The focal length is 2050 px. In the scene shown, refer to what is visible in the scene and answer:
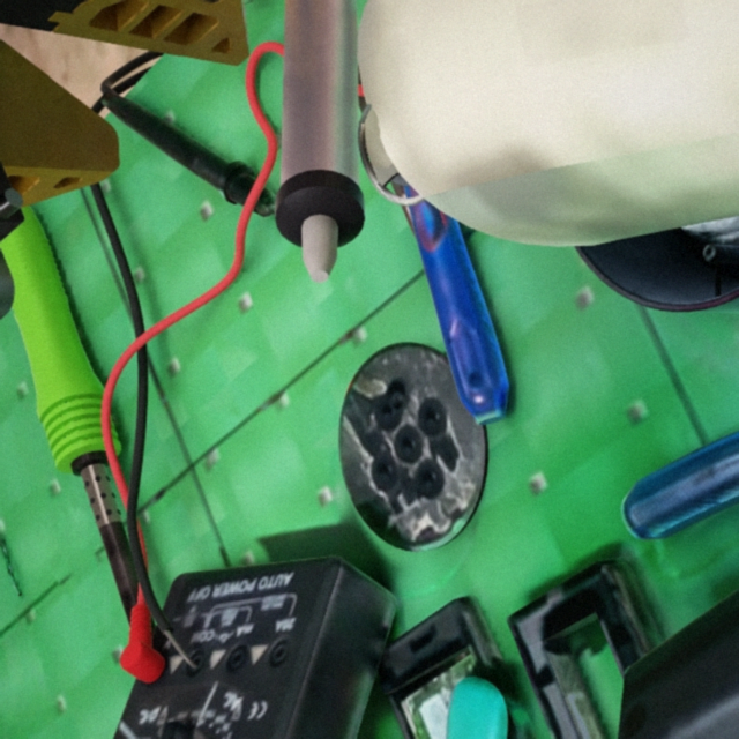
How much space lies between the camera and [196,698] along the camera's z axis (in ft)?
2.277

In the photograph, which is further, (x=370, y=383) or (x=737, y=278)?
(x=370, y=383)

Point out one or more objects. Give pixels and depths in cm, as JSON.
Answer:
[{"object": "blue screwdriver", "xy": [670, 499], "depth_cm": 60.1}, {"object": "black open casing", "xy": [616, 604], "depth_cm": 61.8}, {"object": "black test probe", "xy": [216, 171], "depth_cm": 75.1}]

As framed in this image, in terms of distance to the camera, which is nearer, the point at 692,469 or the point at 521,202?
the point at 521,202

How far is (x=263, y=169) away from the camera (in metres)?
0.728

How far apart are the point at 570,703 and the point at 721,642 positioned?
110mm

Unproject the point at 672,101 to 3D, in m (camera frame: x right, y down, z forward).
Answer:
(0.049, -0.043, 0.329)

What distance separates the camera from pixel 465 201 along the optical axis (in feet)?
1.171

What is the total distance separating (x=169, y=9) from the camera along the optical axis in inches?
17.65

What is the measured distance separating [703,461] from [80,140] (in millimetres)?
208

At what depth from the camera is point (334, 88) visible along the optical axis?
1.734 ft

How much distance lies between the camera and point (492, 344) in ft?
2.170

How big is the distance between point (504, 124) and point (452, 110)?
10 millimetres

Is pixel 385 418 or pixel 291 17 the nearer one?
pixel 291 17

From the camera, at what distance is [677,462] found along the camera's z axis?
0.603m

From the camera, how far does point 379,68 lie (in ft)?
1.168

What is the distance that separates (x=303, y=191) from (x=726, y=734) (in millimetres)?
174

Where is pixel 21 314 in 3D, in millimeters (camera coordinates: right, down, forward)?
(-140, -22, 822)
